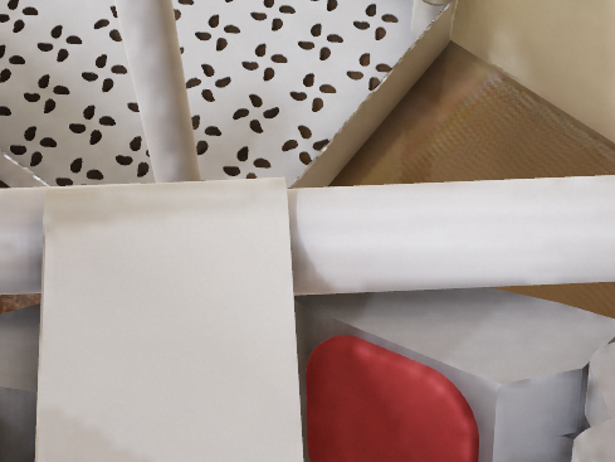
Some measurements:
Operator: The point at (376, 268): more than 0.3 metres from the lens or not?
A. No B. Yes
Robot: A
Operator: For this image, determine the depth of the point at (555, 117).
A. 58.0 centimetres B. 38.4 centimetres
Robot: A
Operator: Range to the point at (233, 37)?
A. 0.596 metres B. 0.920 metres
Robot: A
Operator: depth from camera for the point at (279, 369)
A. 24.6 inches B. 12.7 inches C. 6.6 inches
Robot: C
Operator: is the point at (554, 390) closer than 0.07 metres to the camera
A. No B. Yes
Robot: A
